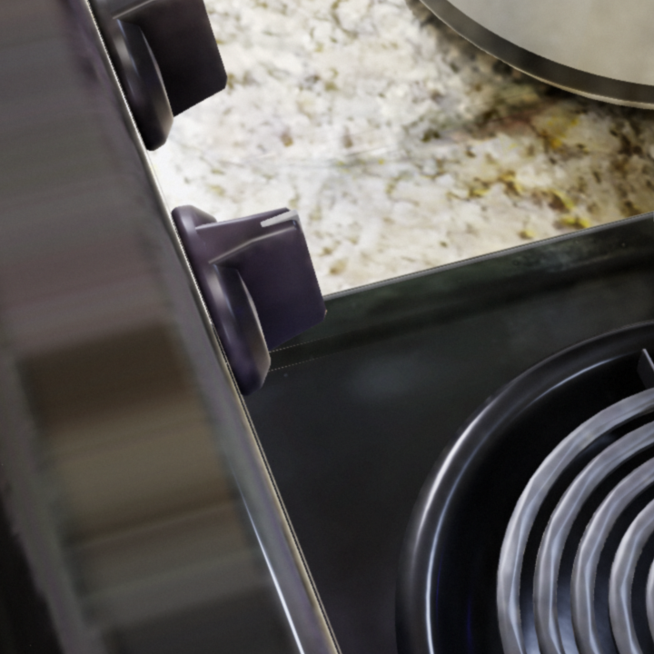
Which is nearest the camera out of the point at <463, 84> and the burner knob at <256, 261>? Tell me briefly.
The burner knob at <256, 261> is closer to the camera.

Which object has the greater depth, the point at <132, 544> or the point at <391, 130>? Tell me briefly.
The point at <391, 130> lies farther out.

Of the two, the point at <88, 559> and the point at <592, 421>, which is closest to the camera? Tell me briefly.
That would be the point at <88, 559>.

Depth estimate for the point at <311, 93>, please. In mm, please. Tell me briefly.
The depth is 854 mm.

